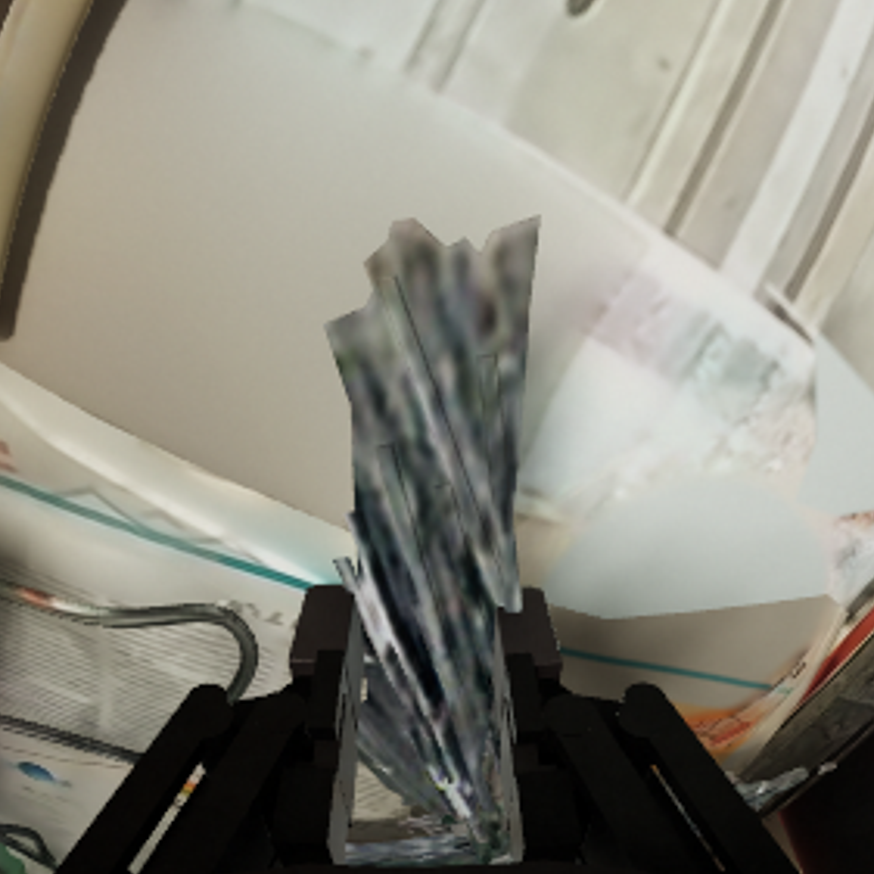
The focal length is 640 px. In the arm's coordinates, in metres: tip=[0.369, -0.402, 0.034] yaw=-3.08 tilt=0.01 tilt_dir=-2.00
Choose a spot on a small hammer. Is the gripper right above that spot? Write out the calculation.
Small hammer: at (41, 23)
Going straight down, the gripper lands at: (423, 445)
Error right in the image: about -0.084 m
Error up in the image: about 0.110 m
Image right, in the arm's axes = (cos(yaw), sin(yaw)) = (cos(-3.08), sin(-3.08)) = (-0.998, -0.062)
Image up, in the arm's axes = (-sin(yaw), cos(yaw)) = (0.062, -0.998)
Move = error right * image right + error up * image up = -0.084 * (-0.998, -0.062) + 0.110 * (0.062, -0.998) = (0.091, -0.105) m
New position = tip + move = (0.369, -0.402) + (0.091, -0.105) = (0.460, -0.507) m
Distance to move = sqrt(0.091^2 + (-0.105)^2) = 0.139 m
Lined up (within 0.02 m)? 0.139 >= 0.02, so no
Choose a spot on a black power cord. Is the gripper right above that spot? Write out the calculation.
Black power cord: at (250, 667)
Going straight down, the gripper lands at: (423, 445)
Error right in the image: about -0.055 m
Error up in the image: about -0.077 m
Image right, in the arm's axes = (cos(yaw), sin(yaw)) = (cos(-3.08), sin(-3.08)) = (-0.998, -0.062)
Image up, in the arm's axes = (-sin(yaw), cos(yaw)) = (0.062, -0.998)
Move = error right * image right + error up * image up = -0.055 * (-0.998, -0.062) + (-0.077) * (0.062, -0.998) = (0.050, 0.080) m
New position = tip + move = (0.369, -0.402) + (0.050, 0.080) = (0.419, -0.322) m
Distance to move = sqrt(0.050^2 + 0.080^2) = 0.094 m
Lined up (within 0.02 m)? 0.094 >= 0.02, so no
